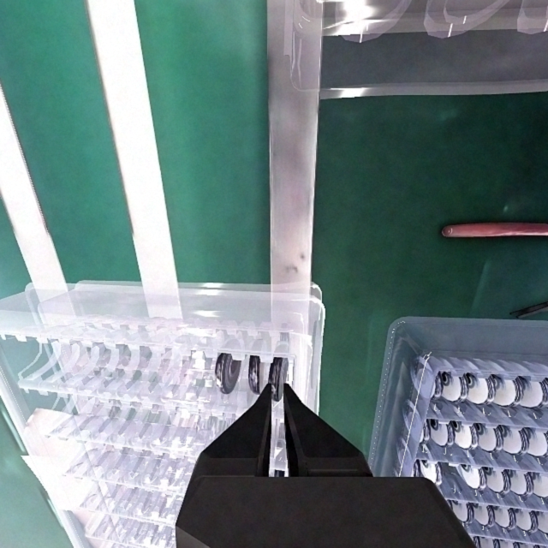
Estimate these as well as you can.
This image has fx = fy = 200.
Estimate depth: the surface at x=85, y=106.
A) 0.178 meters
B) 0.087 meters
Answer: A
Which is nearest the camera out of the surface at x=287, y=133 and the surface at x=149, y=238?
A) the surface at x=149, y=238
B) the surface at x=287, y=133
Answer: B
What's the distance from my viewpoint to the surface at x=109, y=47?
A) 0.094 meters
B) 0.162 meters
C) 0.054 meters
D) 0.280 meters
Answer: B
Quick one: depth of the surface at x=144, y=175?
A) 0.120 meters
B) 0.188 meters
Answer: B
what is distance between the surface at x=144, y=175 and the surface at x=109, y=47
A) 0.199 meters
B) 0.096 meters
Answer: B
